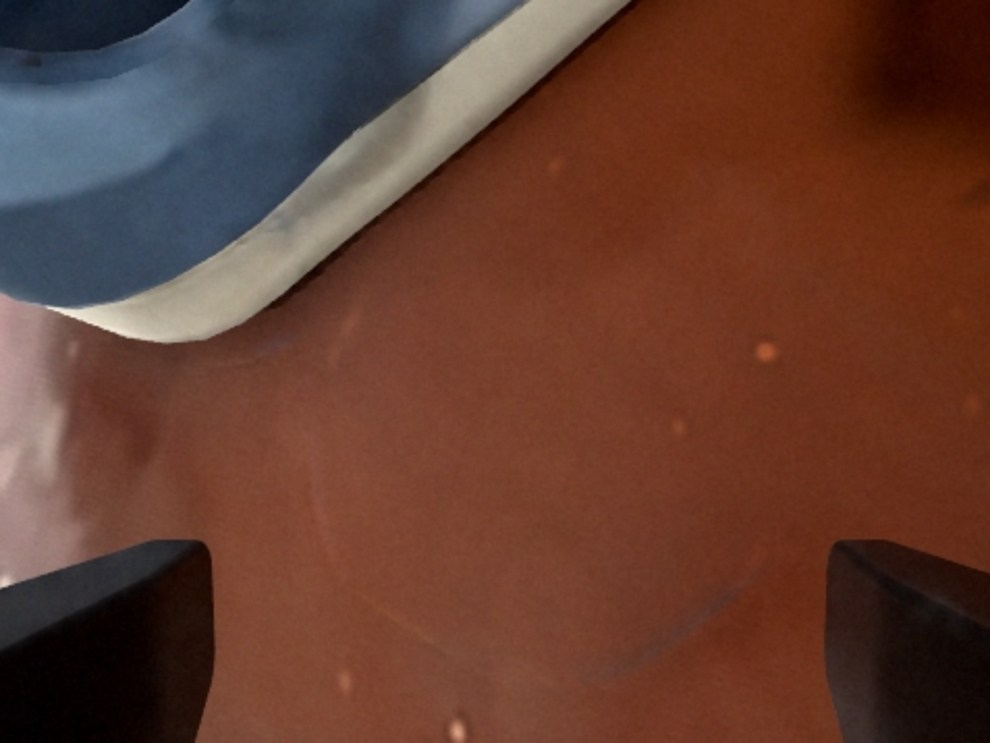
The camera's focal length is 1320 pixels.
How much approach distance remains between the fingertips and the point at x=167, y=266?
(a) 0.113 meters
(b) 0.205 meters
(a) 0.113 meters
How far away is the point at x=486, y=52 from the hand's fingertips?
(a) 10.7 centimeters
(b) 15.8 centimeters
(b) 15.8 centimeters
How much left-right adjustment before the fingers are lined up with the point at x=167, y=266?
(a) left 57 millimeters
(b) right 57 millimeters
(a) left 57 millimeters
